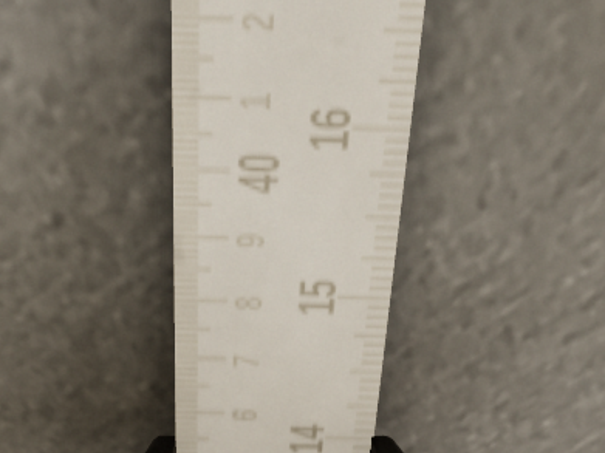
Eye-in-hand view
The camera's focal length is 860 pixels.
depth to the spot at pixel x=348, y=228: 0.114 m
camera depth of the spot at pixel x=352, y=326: 0.122 m
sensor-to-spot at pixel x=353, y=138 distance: 0.108 m
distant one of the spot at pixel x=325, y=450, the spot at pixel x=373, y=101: The spot at pixel x=325, y=450
